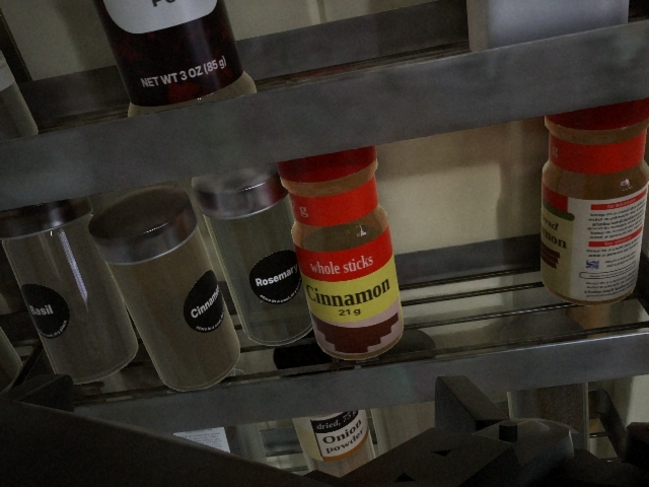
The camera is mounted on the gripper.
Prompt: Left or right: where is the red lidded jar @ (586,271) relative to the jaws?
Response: right

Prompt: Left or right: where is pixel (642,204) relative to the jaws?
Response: right

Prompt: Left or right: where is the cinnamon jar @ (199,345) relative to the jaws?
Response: left

